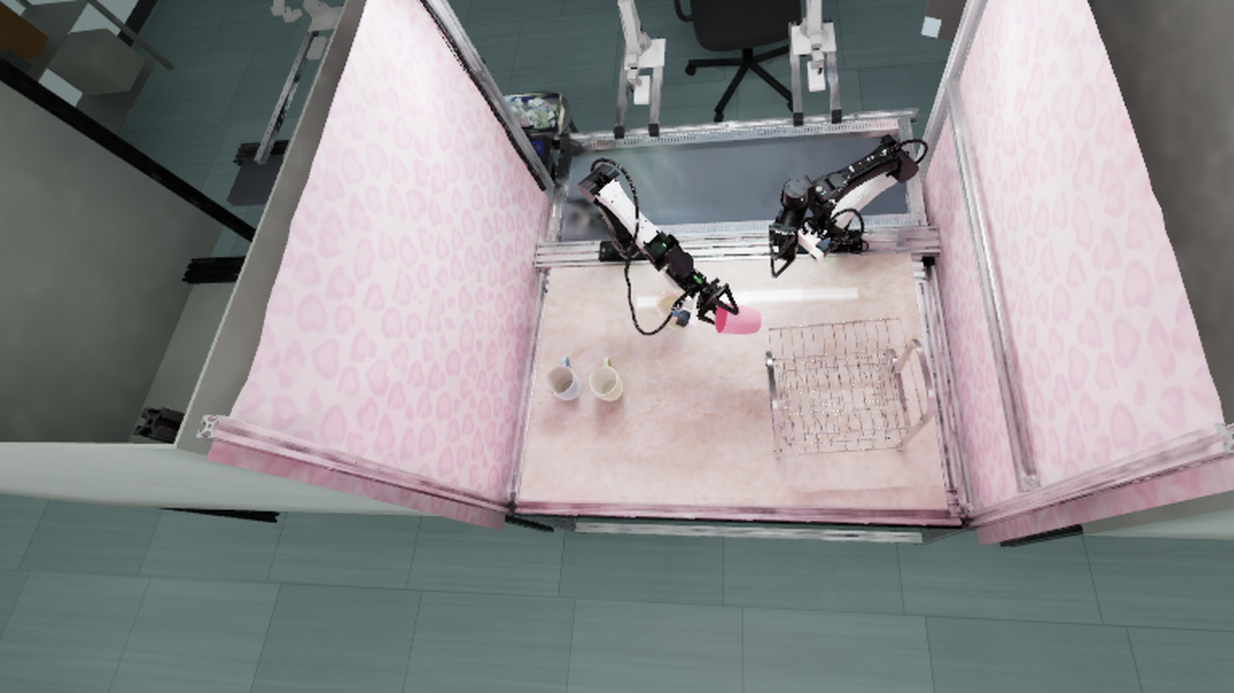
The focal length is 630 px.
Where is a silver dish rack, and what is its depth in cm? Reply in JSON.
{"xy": [896, 364], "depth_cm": 155.0}
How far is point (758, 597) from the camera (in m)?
2.177
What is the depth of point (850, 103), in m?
3.060
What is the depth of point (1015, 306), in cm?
128.9
